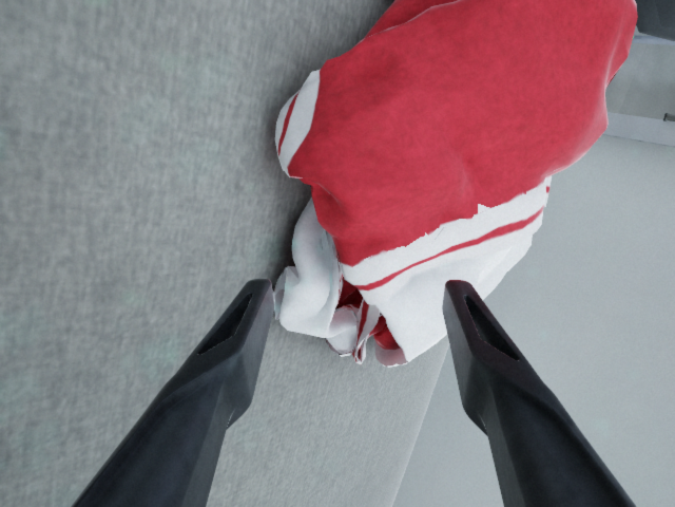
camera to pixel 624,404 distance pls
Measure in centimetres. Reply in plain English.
In camera coordinates, pixel 624,404 has a depth of 51.1 cm.

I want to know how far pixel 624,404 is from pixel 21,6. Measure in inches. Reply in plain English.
Taking depth into account, pixel 624,404 and pixel 21,6 are 24.9 in apart.

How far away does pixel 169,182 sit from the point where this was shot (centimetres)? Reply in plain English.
The depth of pixel 169,182 is 12.8 cm.

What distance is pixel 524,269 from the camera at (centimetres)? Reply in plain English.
The camera is separated from pixel 524,269 by 58.9 cm.

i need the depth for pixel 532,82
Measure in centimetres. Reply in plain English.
The distance from the camera to pixel 532,82 is 14.0 cm.

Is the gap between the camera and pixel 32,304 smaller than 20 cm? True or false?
true

